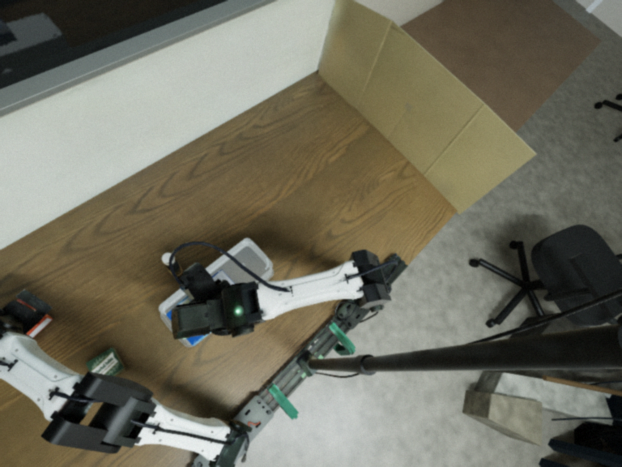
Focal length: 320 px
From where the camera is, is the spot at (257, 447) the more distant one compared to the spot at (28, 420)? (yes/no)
Yes
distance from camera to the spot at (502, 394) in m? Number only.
1.61
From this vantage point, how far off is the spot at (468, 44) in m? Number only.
1.63
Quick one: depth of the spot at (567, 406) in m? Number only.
1.66
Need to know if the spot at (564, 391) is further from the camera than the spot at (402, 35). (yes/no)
Yes
